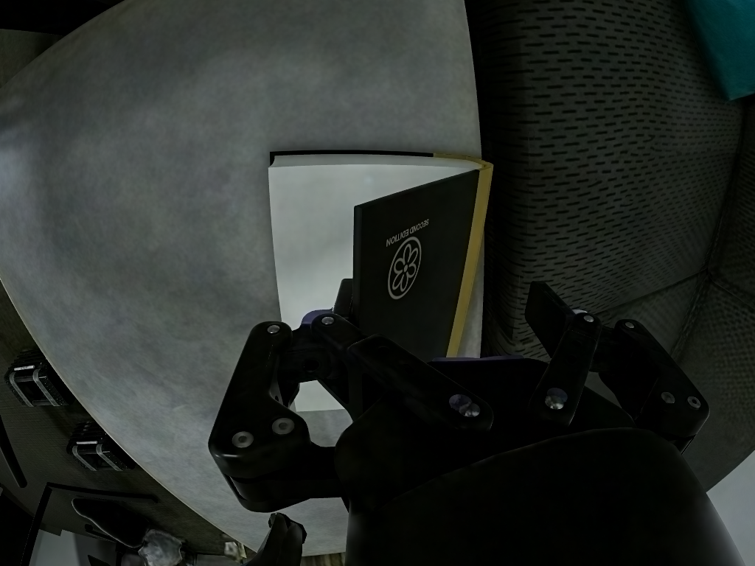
**Question:** How much do the fingers need to go left or right to get in line with the spot at <94, 41>?
**Answer:** Left 0.263 metres.

**Question:** How far in front of the tool tip does the spot at <543, 119> sit along the approach axis, ignoring sideways offset?
**Answer:** 0.182 metres.

**Question:** left shift needed to align gripper with the spot at <543, 119>? Write 1 for yes and 0 for no.
**Answer:** 0

**Question:** How much do the fingers need to go left or right to get in line with the spot at <656, 132>?
**Answer:** Right 0.314 metres.

**Question:** How far in front of the end effector tip, along its axis, is the spot at <94, 41>?
**Answer:** 0.059 metres.

